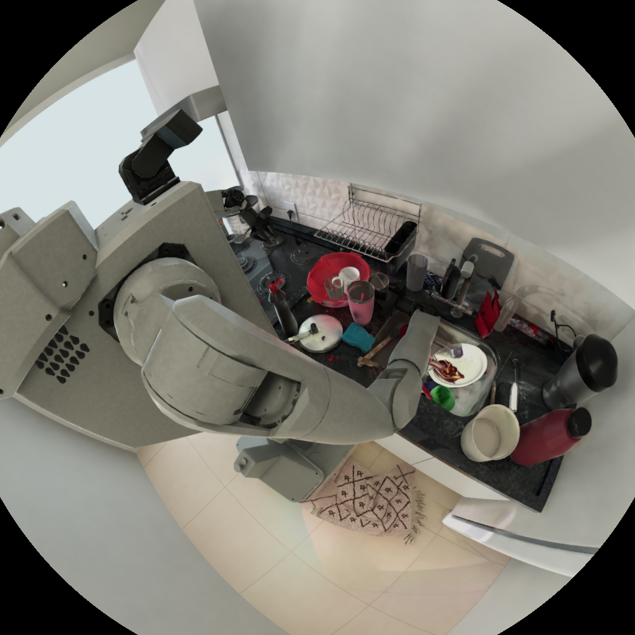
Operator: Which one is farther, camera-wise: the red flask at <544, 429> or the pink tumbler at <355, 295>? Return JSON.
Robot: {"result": "pink tumbler"}
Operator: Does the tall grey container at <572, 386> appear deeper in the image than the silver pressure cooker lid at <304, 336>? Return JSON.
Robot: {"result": false}
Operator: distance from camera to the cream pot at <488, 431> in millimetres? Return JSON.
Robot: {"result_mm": 600}
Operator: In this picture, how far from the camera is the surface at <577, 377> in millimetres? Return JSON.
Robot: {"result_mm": 424}
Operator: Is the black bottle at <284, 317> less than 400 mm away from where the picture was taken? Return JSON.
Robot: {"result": false}
